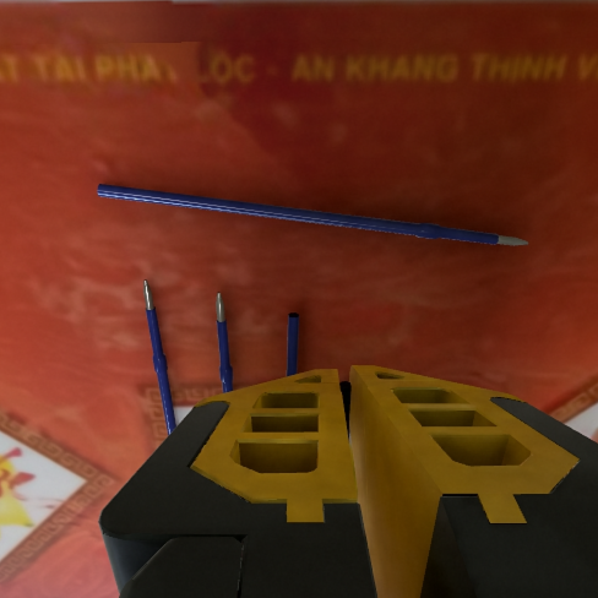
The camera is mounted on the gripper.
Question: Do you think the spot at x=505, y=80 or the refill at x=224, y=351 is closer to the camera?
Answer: The spot at x=505, y=80

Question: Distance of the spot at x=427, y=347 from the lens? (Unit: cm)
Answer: 13.5cm

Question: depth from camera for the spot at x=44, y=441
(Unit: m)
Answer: 0.151m

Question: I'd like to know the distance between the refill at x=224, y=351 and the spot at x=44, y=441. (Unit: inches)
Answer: 2.8in

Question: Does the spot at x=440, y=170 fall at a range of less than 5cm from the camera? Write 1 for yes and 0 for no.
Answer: 0

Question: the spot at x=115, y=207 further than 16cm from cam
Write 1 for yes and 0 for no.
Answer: 0

